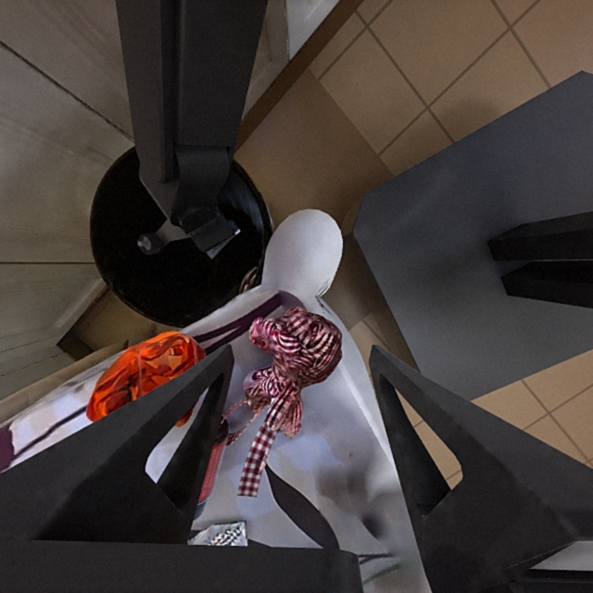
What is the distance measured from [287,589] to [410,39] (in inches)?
41.76

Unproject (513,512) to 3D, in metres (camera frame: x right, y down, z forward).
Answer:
(0.043, 0.043, 0.039)

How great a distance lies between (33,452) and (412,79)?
1.089 m

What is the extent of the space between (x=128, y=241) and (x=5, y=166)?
0.182 m

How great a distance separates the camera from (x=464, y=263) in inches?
18.30

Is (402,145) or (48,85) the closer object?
(48,85)

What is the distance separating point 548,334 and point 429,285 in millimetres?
326

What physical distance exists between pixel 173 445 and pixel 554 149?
32.48 inches

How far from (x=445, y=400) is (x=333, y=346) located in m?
0.046

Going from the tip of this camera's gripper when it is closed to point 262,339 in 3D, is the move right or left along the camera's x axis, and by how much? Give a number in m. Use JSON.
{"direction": "left", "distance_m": 0.023}

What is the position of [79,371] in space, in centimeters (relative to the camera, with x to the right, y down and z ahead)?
(-47.2, 16.2, 42.5)

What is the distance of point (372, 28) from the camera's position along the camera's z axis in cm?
59.5

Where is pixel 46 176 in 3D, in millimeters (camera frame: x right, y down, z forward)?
(-443, -213, 347)

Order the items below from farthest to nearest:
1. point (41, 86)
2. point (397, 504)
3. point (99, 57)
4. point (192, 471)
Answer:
point (99, 57)
point (41, 86)
point (397, 504)
point (192, 471)

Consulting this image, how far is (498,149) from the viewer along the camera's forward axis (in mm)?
424

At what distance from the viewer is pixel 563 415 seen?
78.6 centimetres

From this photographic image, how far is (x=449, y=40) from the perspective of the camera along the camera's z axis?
59.4cm

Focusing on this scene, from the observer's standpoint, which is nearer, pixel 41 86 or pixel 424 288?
pixel 41 86

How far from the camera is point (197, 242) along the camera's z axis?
1.080 feet

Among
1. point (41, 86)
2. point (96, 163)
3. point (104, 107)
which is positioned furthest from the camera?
point (96, 163)

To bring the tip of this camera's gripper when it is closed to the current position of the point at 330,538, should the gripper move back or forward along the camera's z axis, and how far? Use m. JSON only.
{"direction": "forward", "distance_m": 0.052}

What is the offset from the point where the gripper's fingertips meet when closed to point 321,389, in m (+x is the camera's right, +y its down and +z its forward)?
(0.016, 0.035, 0.030)

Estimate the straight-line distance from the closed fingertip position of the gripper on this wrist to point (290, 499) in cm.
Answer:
14.0

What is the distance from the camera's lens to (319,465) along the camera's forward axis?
5.97 inches

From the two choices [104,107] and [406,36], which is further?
[406,36]

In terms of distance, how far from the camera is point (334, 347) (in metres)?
0.096

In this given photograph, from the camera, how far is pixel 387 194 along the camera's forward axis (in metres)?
0.445
